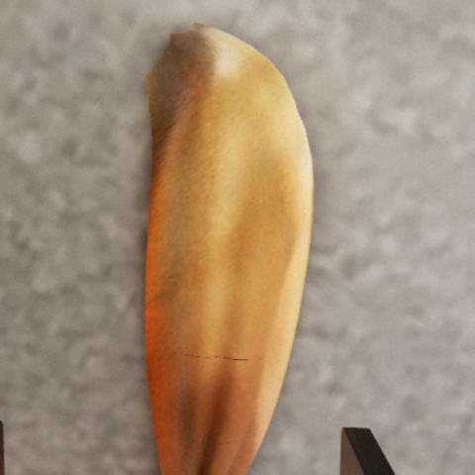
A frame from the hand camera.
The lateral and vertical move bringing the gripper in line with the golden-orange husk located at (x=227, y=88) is 1.4 cm right and 11.0 cm up.
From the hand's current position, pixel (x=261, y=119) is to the right.
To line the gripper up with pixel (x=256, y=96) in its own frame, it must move 10.6 cm up.
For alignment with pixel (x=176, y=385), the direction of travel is left.
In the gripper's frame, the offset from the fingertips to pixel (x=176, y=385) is 1.2 cm left, 3.5 cm down and 12.3 cm forward.
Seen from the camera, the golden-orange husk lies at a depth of 25.1 cm.
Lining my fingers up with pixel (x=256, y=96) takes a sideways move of 2.7 cm right.
